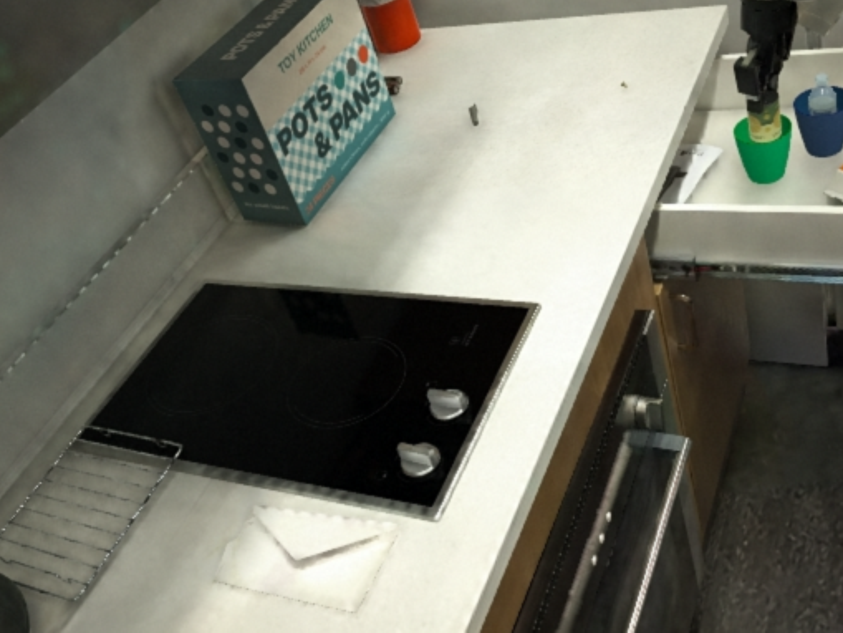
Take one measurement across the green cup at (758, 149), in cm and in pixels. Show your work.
Actual size ≈ 6.8 cm
Opposite edges: (739, 149), (789, 149)
Size in pixels = 789 - 739 = 50 px
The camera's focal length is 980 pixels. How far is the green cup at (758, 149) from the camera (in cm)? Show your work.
Distance from the camera = focal length * actual size / size in pixels = 980 * 6.8 / 50 = 133.3 cm
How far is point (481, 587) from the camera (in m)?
0.857
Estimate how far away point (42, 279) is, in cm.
119.7
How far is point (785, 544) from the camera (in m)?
1.774
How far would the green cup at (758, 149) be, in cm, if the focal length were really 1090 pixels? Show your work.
Distance from the camera = focal length * actual size / size in pixels = 1090 * 6.8 / 50 = 148.2 cm
